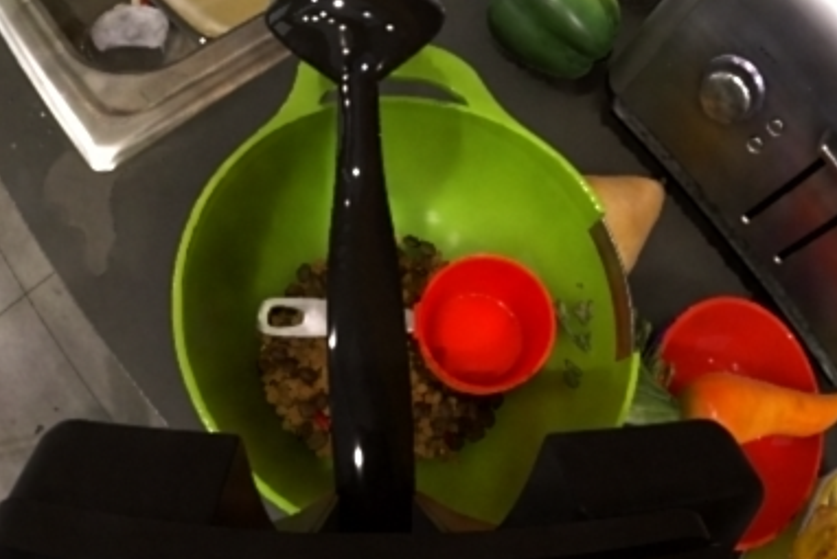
Q: Vertically, in the tool's frame, how far is it from the tool tip's line to the silver toaster at 787,62 in metres? Format: JSON Count down as positive.
A: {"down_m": -0.103}
Q: which way to nudge the arm for the green bell pepper at 535,20, left or right
Format: JSON
A: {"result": "right"}
Q: gripper pushed 0.2 metres where it points... still short of the silver toaster at 787,62? Format: JSON
A: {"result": false}
Q: What is the forward (approach-axis) distance from the jaw tips to the green bell pepper at 535,20 in metres? Format: JSON
A: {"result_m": 0.264}
Q: Is the silver toaster at 787,62 left or right of the robot hand? Format: JSON
A: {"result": "right"}
